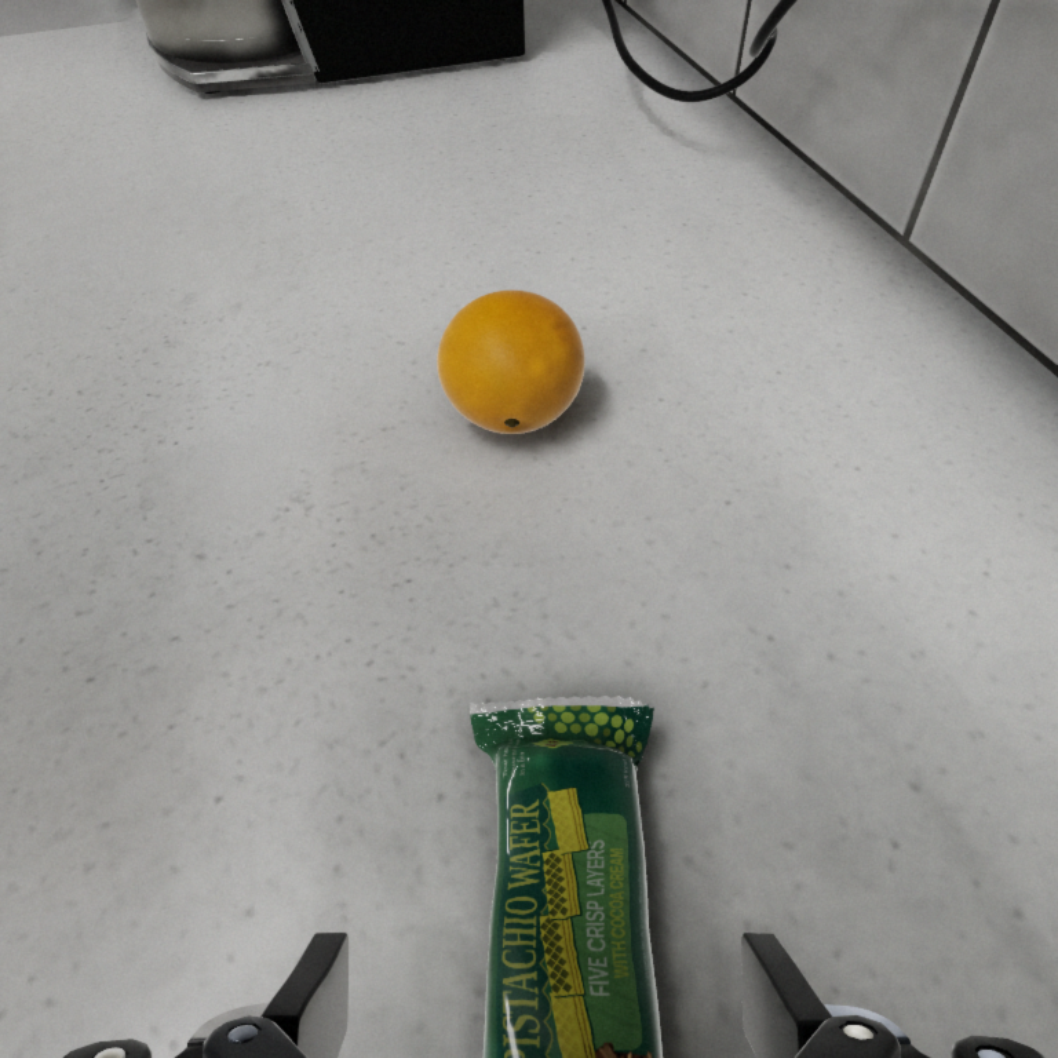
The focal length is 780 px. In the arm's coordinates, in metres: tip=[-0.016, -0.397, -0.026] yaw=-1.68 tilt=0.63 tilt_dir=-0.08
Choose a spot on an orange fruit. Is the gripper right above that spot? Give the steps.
Orange fruit: pixel (521, 349)
Where the gripper would land: (545, 956)
Error right in the picture ~ -0.006 m
Error up in the picture ~ 0.202 m
Picture right, in the arm's axes = (cos(yaw), sin(yaw)) = (cos(-1.68), sin(-1.68)) = (-0.109, -0.994)
Picture up, in the arm's axes = (-sin(yaw), cos(yaw)) = (0.994, -0.109)
Move = error right * picture right + error up * picture up = -0.006 * (-0.109, -0.994) + 0.202 * (0.994, -0.109) = (0.201, -0.016) m
Goal = tip + move = (-0.016, -0.397) + (0.201, -0.016) = (0.185, -0.413) m
Distance to move = sqrt(0.201**2 + (-0.016)**2) = 0.202 m
Lined up (within 0.02 m)? 0.202 >= 0.02, so no
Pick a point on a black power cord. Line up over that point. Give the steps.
Black power cord: pixel (765, 39)
Where the gripper would land: (545, 956)
Error right in the picture ~ 0.110 m
Error up in the picture ~ 0.374 m
Picture right, in the arm's axes = (cos(yaw), sin(yaw)) = (cos(-1.68), sin(-1.68)) = (-0.109, -0.994)
Picture up, in the arm's axes = (-sin(yaw), cos(yaw)) = (0.994, -0.109)
Move = error right * picture right + error up * picture up = 0.110 * (-0.109, -0.994) + 0.374 * (0.994, -0.109) = (0.360, -0.150) m
Goal = tip + move = (-0.016, -0.397) + (0.360, -0.150) = (0.344, -0.547) m
Distance to move = sqrt(0.360**2 + (-0.150)**2) = 0.390 m
Lined up before moving (within 0.02 m)? 0.390 >= 0.02, so no
